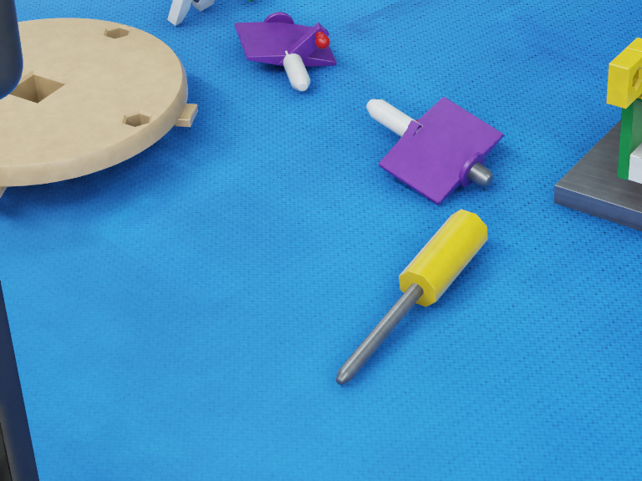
How far is the spot at x=226, y=105 to the vane at x=444, y=146? -> approx 10.4cm
If I'm looking through this camera, how far away is the yellow-handled pin at x=431, y=275? -> 52.2cm.
If I drew a straight line from the yellow-handled pin at x=431, y=275 to the spot at x=460, y=60, how long would it be? -> About 16.9cm apart.
Under 100cm from the camera, the spot at x=16, y=231? True or false? -> true
the depth at the vane at x=444, y=146? -> The camera is 58.6cm from the vane at x=444, y=146.
In the actual world, the spot at x=511, y=39 is how far from the spot at x=510, y=8? -> 2.8cm
I'd like the distance from the camera to the spot at x=226, y=105. -> About 64.4cm.
